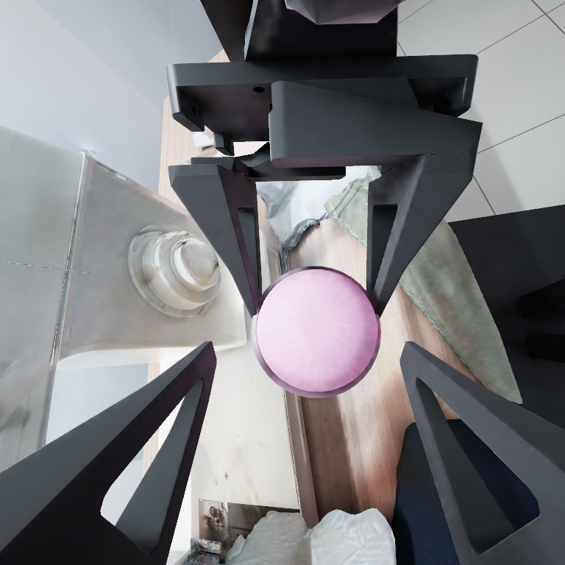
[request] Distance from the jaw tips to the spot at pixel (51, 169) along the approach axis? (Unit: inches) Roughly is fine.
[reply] 3 in
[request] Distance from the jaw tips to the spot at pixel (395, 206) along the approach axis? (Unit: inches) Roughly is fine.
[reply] 2 in
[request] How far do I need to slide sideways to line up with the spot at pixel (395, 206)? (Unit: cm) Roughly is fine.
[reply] right: 5 cm
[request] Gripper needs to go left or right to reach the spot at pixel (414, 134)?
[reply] right
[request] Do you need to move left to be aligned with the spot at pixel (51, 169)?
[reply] yes
